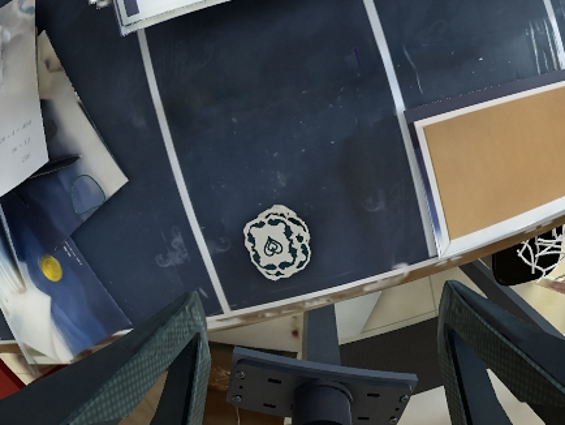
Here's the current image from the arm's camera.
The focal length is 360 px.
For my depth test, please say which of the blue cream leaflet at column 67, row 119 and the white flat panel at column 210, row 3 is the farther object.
the blue cream leaflet
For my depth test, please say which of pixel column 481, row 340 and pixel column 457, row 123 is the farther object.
pixel column 457, row 123
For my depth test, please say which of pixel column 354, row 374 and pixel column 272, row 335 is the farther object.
pixel column 272, row 335
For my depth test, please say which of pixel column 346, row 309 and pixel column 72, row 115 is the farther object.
pixel column 346, row 309
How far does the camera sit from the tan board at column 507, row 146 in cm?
30.3 cm
